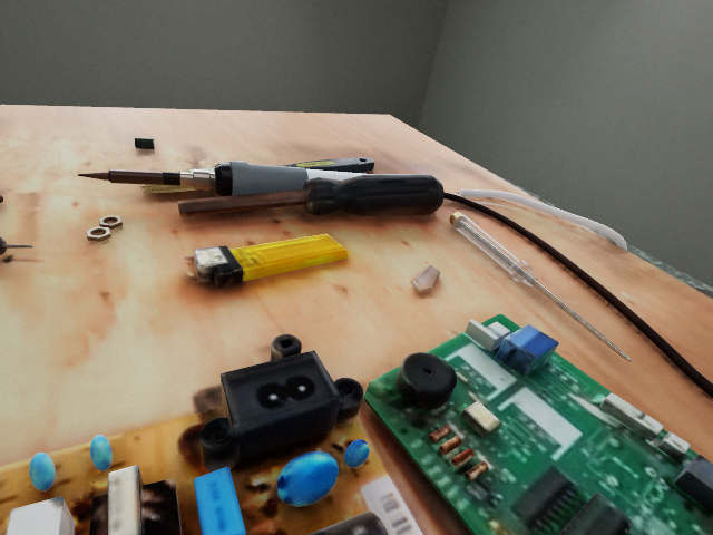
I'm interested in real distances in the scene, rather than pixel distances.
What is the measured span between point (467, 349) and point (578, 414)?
0.145ft

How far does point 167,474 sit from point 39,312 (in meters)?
0.090

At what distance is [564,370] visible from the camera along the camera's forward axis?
0.160 metres

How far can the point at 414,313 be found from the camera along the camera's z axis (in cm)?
18.9

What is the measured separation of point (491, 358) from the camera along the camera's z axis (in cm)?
16.2

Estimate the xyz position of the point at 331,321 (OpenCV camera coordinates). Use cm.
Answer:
(-1.1, 2.4, 17.6)

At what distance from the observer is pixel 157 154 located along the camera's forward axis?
0.946ft

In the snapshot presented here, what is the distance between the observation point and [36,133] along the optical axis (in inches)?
11.22

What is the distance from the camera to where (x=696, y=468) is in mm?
121

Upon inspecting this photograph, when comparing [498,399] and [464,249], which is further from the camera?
[464,249]

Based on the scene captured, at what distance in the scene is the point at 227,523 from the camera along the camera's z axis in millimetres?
92

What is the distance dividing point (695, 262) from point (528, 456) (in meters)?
2.367

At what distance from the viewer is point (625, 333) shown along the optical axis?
0.665 feet

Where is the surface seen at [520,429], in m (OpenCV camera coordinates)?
(0.055, 0.055, 0.135)

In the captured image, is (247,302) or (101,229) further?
(101,229)

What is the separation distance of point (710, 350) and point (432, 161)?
0.804ft

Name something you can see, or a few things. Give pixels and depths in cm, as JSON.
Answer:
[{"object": "long black cable", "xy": [647, 331], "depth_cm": 20.1}, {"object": "black handled screwdriver", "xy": [374, 201], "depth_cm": 24.9}, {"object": "clear handled screwdriver", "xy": [516, 273], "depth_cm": 21.9}, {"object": "yellow lighter", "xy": [254, 256], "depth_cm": 19.4}, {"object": "white cable", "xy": [531, 204], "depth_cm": 30.1}]

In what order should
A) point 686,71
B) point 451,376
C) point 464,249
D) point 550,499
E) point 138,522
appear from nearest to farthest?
point 138,522 < point 550,499 < point 451,376 < point 464,249 < point 686,71
